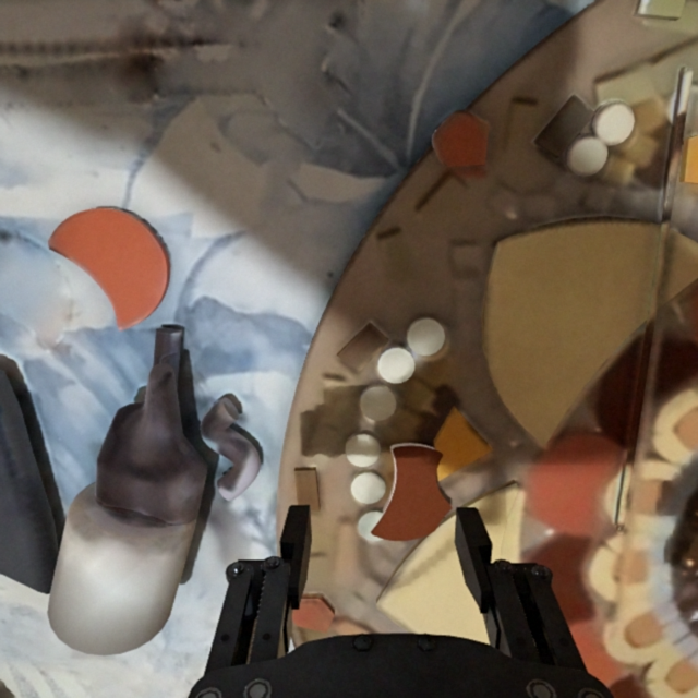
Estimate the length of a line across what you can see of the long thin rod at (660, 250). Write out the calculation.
Physical size ≈ 18.8 cm
Opposite edges: (618, 534), (688, 67)
Apparent size = sqrt((688 - 618)^2 + (534 - 67)^2) = 472 px
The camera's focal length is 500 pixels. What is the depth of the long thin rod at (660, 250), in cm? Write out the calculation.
Depth = focal length * physical size / apparent size = 500 * 18.8 / 472 = 19.9 cm
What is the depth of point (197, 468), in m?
0.215
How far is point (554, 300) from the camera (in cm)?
20.1
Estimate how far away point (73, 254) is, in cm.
20.7
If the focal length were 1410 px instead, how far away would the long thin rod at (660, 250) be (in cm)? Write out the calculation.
Depth = focal length * physical size / apparent size = 1410 * 18.8 / 472 = 56.2 cm
